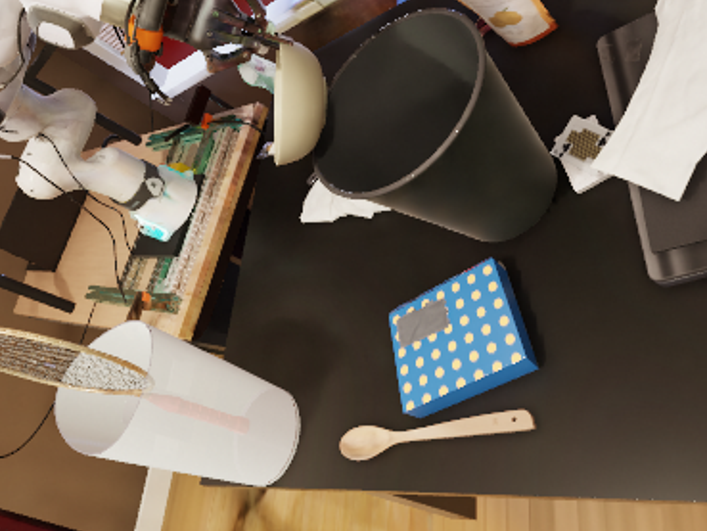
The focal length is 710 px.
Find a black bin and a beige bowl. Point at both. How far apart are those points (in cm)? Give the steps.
Black bin: pixel (387, 140), depth ≈ 106.6 cm
Beige bowl: pixel (303, 121), depth ≈ 85.3 cm
Difference across the image ≈ 13.5 cm
Depth difference = 106.6 - 85.3 = 21.3 cm
Distance = sqrt(difference across the image^2 + depth difference^2) = sqrt(13.5^2 + 21.3^2) = 25.2 cm
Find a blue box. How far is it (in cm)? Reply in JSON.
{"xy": [493, 347], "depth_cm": 90.7}
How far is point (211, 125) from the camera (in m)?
1.820
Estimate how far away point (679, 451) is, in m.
0.737
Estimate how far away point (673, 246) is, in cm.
80.6
